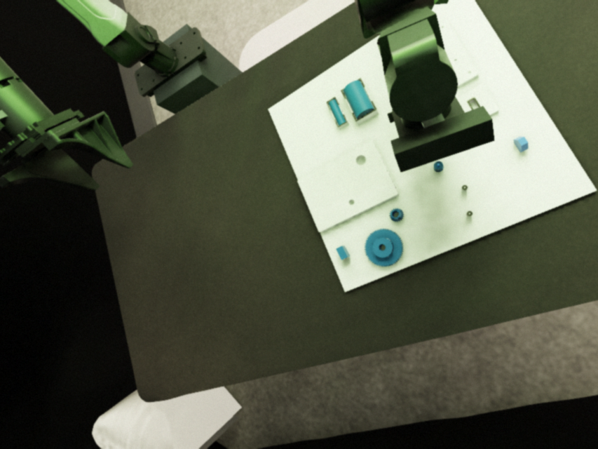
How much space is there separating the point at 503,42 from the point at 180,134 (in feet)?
2.08

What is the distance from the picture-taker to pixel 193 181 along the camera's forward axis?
29.24 inches

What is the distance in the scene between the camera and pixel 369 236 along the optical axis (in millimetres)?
567

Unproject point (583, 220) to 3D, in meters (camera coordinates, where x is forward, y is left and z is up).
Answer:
(0.470, -0.391, 0.006)

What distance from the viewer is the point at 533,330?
1.19m

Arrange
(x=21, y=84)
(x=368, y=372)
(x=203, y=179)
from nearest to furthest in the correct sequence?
(x=21, y=84)
(x=203, y=179)
(x=368, y=372)

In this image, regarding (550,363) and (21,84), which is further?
(550,363)

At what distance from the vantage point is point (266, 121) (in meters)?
0.68

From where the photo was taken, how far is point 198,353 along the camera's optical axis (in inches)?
27.85

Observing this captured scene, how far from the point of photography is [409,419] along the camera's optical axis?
1.33 meters

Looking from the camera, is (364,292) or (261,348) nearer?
(364,292)

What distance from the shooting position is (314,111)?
2.077ft

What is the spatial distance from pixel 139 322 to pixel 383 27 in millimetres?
760

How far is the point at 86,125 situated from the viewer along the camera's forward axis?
1.467ft

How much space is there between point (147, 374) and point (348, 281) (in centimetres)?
51.6

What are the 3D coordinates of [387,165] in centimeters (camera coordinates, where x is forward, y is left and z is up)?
(57.4, -14.8, 9.9)

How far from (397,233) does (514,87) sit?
27.6cm
